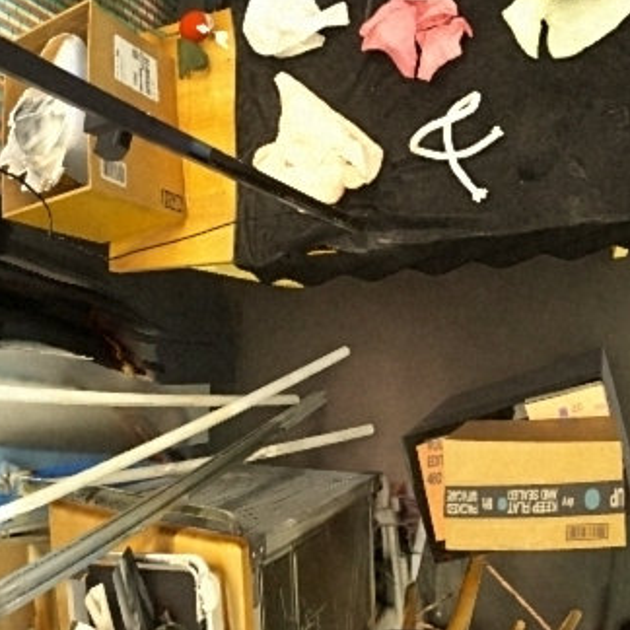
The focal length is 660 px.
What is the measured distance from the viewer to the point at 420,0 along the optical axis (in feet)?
3.796

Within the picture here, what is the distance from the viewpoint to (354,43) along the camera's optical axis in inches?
49.06

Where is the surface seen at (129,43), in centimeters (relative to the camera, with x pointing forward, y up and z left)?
(126.1, 55.0, 40.6)

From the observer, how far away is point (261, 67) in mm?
1332

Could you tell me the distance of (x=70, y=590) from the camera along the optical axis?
1254mm

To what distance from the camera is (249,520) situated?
56.49 inches

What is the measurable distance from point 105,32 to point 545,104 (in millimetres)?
877

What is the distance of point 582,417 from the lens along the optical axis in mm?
1338

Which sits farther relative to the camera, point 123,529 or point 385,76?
point 385,76

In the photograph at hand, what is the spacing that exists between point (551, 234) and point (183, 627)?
3.366 ft

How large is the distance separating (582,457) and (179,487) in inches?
30.57

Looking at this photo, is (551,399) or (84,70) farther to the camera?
(551,399)

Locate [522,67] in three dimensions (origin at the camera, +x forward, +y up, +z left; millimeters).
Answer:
(1106, 453, -384)

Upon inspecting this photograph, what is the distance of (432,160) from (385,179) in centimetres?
9.7

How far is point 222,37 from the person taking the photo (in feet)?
4.527

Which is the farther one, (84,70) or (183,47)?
(183,47)

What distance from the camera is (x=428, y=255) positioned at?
1.241 metres

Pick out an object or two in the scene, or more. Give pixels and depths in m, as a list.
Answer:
- pink cloth (389,28): 1.131 m
- tub (156,625): 1.212 m
- peach cloth (321,142): 1.216 m
- taped cardboard box (502,479): 1.169 m
